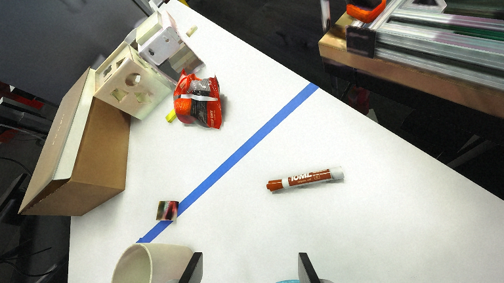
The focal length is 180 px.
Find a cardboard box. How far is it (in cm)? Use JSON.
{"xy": [76, 132], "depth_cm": 45.6}
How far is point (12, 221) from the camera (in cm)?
113.9
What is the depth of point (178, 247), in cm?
30.4
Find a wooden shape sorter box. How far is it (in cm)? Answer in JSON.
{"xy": [152, 86], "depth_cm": 54.1}
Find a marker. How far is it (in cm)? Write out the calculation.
Position in the image: (325, 173)
Endpoints: (282, 183), (343, 171)
Size in the image = sqrt((343 - 282)**2 + (183 - 171)**2) = 62 px
Physical size ~ 9.2 cm
Depth = focal length * physical size / size in the image = 180 * 9.2 / 62 = 26.7 cm
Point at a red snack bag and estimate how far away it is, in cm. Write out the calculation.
Position in the image: (196, 94)
Endpoints: (195, 124), (201, 79)
Size in the image = sqrt((201 - 195)**2 + (124 - 79)**2) = 45 px
Physical size ~ 11.0 cm
Depth = focal length * physical size / size in the image = 180 * 11.0 / 45 = 44.0 cm
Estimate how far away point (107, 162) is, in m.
0.49
